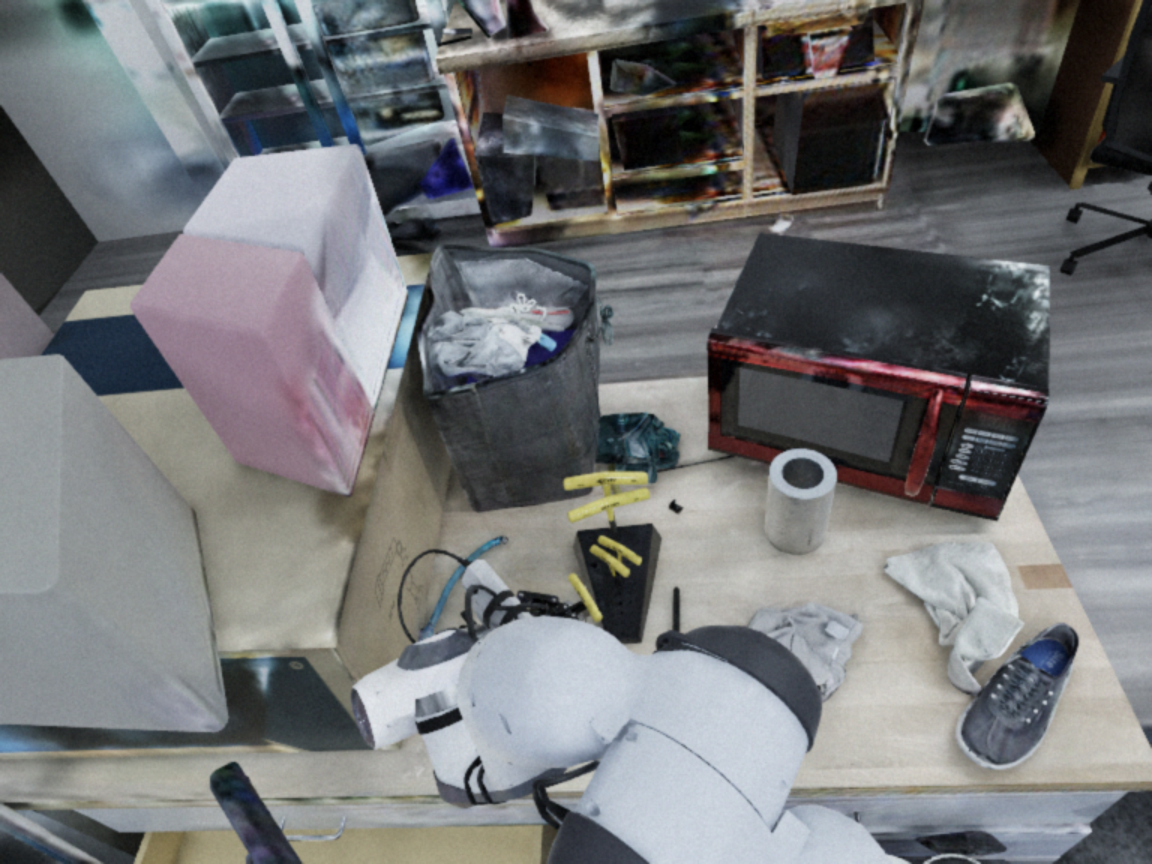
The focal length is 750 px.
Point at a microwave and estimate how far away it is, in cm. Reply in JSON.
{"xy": [897, 324], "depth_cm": 115.9}
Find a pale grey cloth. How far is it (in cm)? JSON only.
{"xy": [971, 626], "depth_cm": 103.1}
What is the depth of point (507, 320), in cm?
139.3
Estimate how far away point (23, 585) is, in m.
0.61
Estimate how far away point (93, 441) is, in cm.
80.3
